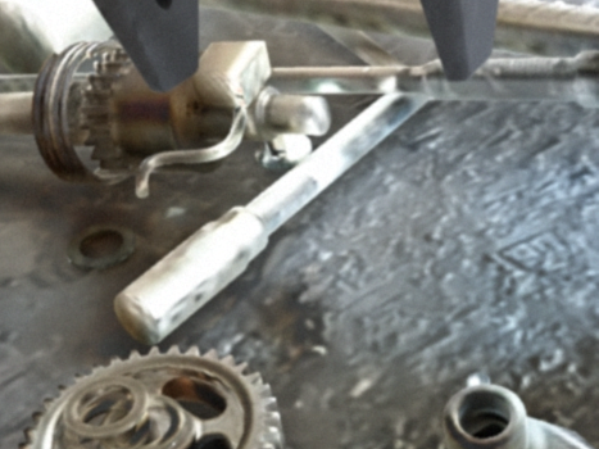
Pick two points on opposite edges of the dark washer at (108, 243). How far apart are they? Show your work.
Physical size ~ 2.2 cm
Edge pixels: (68, 257), (135, 234)
Size in pixels = sqrt((135 - 68)**2 + (257 - 234)**2) = 71 px
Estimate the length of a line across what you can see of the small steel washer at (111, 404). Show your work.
Physical size ~ 2.2 cm
Edge pixels: (65, 420), (147, 393)
Size in pixels = sqrt((147 - 65)**2 + (420 - 393)**2) = 86 px
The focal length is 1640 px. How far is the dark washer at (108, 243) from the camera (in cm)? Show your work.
Depth = focal length * physical size / size in pixels = 1640 * 2.2 / 71 = 50.8 cm
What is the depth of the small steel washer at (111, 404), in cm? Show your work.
Depth = focal length * physical size / size in pixels = 1640 * 2.2 / 86 = 42.0 cm
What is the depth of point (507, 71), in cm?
50.4
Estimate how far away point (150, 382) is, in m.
0.430
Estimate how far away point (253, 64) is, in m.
0.490
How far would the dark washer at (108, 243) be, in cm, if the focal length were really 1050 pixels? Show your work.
Depth = focal length * physical size / size in pixels = 1050 * 2.2 / 71 = 32.5 cm
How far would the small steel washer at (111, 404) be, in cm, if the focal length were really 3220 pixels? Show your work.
Depth = focal length * physical size / size in pixels = 3220 * 2.2 / 86 = 82.4 cm
